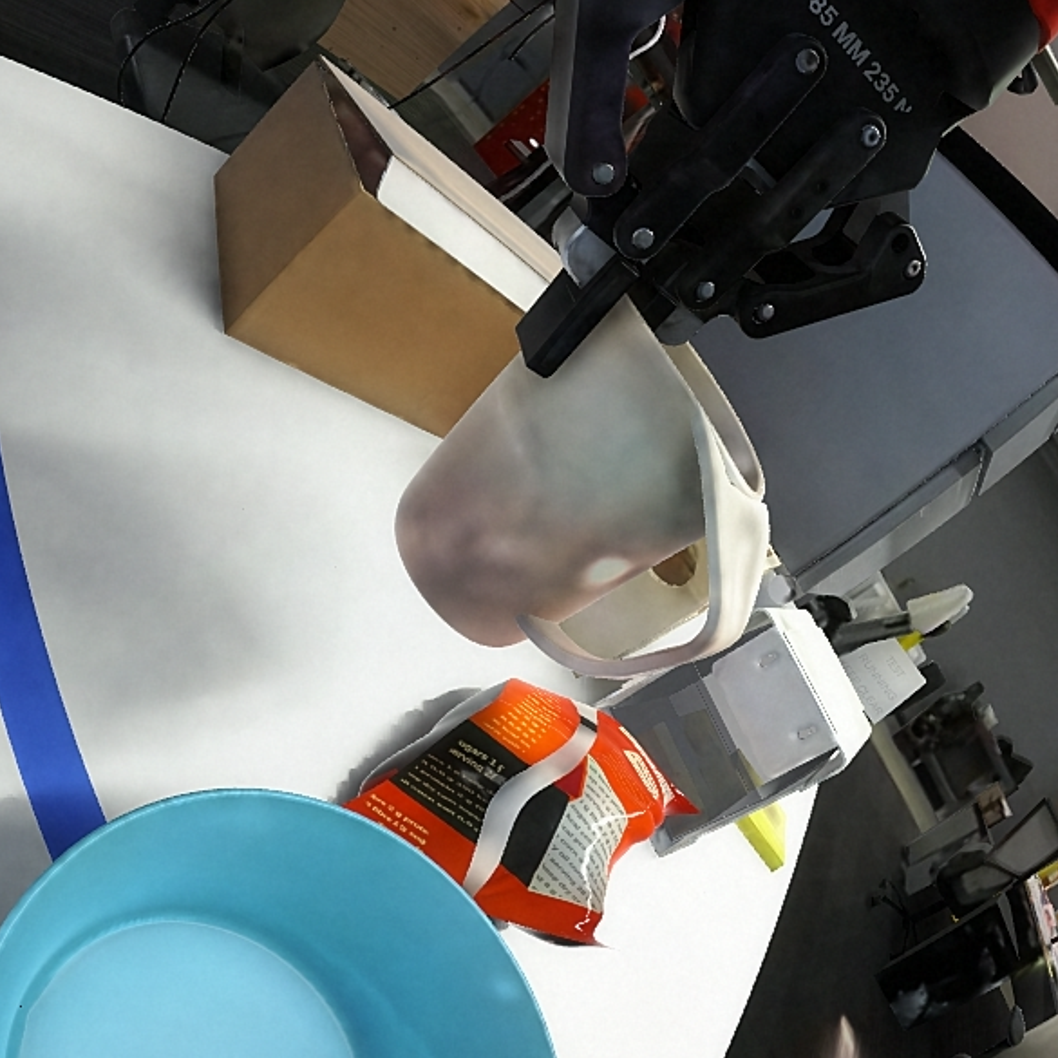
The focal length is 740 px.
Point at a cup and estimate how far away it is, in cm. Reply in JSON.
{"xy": [621, 474], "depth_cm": 17.9}
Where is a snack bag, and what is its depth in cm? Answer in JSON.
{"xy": [512, 812], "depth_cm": 26.0}
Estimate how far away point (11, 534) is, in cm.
22.8
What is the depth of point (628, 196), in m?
0.163
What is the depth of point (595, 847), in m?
0.256
